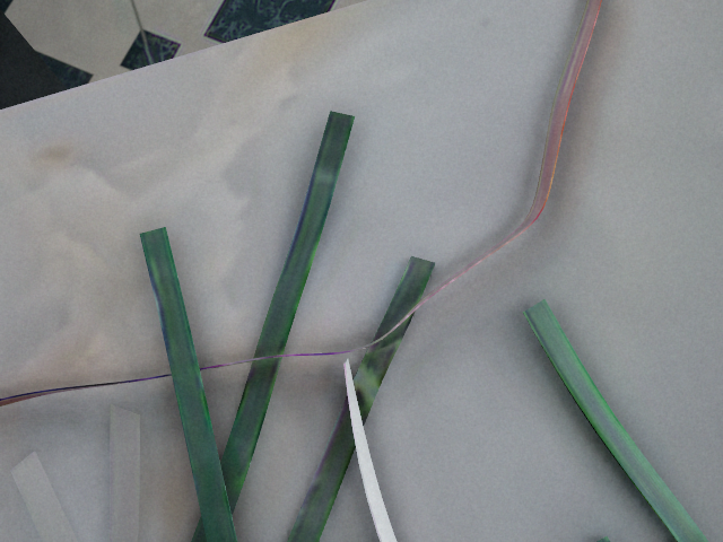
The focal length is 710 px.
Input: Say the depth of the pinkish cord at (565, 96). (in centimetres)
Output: 25.6
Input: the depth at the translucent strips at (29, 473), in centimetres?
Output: 22.5
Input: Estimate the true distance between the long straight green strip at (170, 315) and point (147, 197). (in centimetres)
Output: 5.1
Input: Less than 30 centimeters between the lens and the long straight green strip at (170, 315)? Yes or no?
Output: yes
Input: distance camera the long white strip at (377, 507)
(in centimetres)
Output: 22.2
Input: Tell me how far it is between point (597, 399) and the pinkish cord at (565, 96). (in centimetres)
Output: 10.8
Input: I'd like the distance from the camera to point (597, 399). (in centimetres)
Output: 22.9
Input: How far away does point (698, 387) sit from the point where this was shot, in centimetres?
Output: 23.6
